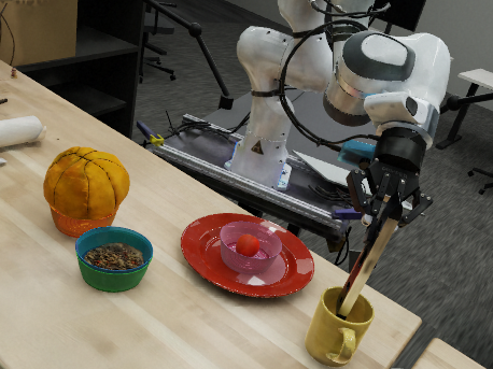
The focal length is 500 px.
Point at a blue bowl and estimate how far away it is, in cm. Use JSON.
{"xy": [102, 233], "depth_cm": 84.5}
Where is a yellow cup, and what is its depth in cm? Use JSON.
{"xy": [338, 343], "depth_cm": 76.0}
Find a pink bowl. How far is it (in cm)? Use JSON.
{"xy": [259, 232], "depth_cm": 99.0}
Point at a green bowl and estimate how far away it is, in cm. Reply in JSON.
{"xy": [131, 278], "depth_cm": 78.8}
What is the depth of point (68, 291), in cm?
77.5
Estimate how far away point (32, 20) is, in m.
2.08
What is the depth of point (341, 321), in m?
0.74
